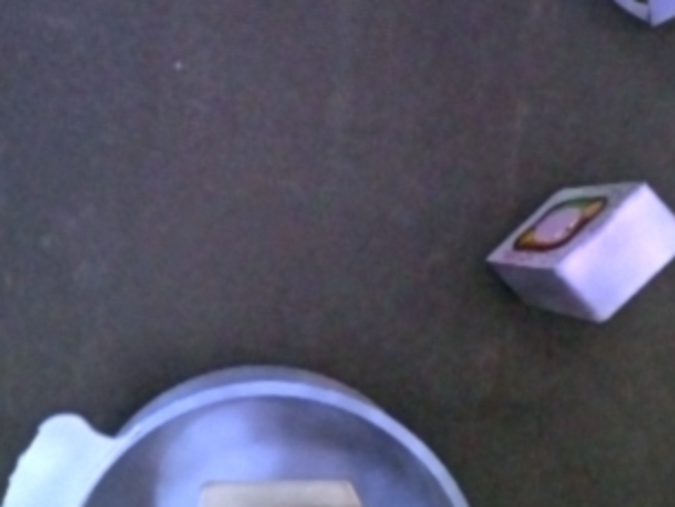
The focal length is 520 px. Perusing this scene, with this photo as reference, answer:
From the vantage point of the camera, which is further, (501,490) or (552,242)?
(501,490)

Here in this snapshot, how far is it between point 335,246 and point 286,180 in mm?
30

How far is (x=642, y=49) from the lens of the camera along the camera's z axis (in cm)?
21.5

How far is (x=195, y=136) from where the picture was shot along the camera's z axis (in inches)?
7.05

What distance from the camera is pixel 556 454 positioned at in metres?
0.215

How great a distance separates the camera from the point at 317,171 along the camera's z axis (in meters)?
0.190

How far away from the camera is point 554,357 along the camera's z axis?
0.699 feet

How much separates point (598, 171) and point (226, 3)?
147 mm

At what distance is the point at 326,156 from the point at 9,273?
12.1 centimetres

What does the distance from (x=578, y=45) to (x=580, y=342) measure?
4.22 inches

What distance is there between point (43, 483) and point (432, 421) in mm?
135

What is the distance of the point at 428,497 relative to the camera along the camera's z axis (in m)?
0.177

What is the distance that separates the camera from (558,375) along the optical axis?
214 millimetres

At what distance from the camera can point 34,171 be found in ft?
0.545

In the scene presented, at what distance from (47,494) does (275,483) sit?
0.062 metres

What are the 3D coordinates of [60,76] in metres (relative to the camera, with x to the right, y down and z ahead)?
(-0.099, -0.063, 0.167)

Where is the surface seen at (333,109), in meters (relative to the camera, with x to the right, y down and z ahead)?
(-0.004, -0.052, 0.190)

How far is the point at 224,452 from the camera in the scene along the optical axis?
18.4cm

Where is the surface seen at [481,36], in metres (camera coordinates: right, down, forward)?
(0.047, -0.078, 0.201)
